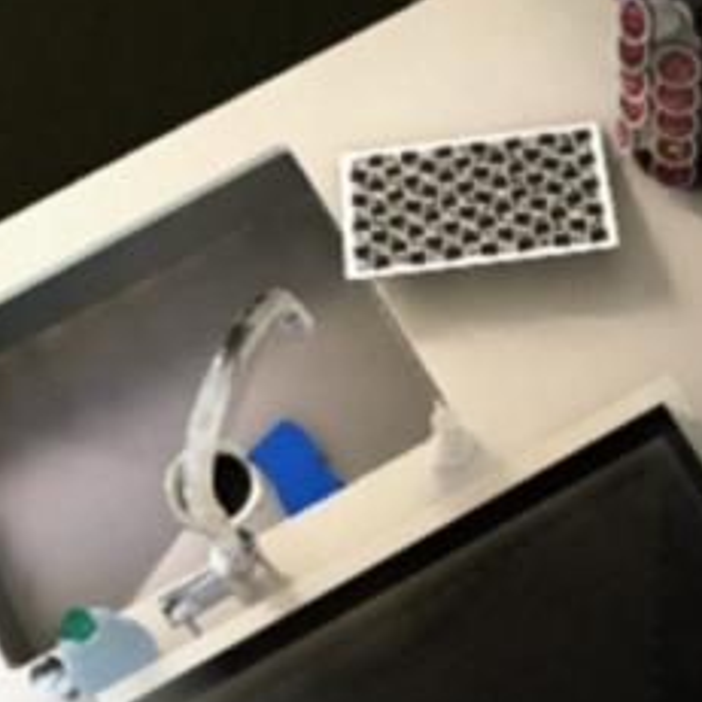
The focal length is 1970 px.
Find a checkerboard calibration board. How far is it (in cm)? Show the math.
Pixel: (414, 223)
Endpoints: (344, 218), (607, 185)
Size in the image = √((607 - 344)² + (218 - 185)²) = 265 px
True size ≈ 29.7 cm
Depth = focal length × true size / size in the image = 1970 × 29.7 / 265 = 220.8 cm
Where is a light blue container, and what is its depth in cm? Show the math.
Pixel: (113, 645)
Endpoints: (64, 665), (136, 622)
Size in the image = √((136 - 64)² + (665 - 622)²) = 84 px
True size ≈ 8.1 cm
Depth = focal length × true size / size in the image = 1970 × 8.1 / 84 = 190.0 cm
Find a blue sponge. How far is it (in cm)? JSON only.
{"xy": [278, 460], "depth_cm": 231.5}
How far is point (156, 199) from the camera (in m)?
2.302
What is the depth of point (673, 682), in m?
2.004
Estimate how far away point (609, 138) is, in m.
2.269
